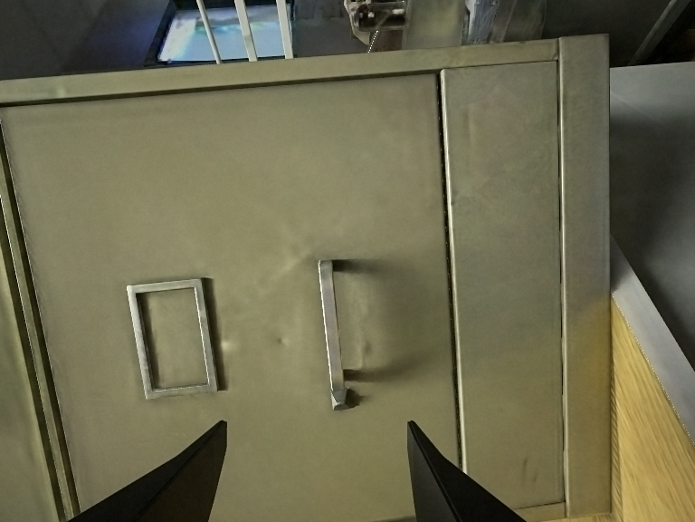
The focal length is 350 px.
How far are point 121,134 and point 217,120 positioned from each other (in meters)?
0.067

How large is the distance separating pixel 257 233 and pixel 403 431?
0.195m

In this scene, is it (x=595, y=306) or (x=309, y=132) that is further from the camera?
(x=595, y=306)

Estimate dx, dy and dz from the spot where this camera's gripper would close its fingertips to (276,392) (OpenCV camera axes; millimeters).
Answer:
(-43, 31, 129)

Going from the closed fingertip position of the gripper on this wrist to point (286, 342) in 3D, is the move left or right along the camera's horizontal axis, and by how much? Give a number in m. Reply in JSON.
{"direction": "left", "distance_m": 0.034}

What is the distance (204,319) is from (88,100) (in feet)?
0.568

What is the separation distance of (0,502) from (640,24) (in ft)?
5.540

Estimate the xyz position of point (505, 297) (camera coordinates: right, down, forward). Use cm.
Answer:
(12.2, 2.8, 27.2)

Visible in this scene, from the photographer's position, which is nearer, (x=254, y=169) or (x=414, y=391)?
(x=254, y=169)

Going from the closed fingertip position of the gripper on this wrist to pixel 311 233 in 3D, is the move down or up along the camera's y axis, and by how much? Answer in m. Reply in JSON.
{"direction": "up", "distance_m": 0.092}

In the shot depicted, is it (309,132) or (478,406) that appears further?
(478,406)

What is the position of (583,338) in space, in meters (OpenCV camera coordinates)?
(0.186, 0.061, 0.278)

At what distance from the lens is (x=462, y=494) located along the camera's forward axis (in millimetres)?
98

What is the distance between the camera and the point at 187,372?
0.269m

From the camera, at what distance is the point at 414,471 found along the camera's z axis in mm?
129

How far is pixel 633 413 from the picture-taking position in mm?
266

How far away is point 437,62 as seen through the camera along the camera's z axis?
0.816 ft

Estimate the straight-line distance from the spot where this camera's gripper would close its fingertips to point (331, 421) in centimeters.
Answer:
14.6

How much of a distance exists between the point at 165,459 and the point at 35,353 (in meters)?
0.123

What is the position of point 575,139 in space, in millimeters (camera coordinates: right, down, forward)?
(167, -89, 259)

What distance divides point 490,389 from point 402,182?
0.578 feet

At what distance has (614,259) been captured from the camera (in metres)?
0.292

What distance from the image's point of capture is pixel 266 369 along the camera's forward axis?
0.272 metres

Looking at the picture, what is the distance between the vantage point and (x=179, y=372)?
0.269m

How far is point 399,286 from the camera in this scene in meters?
0.270
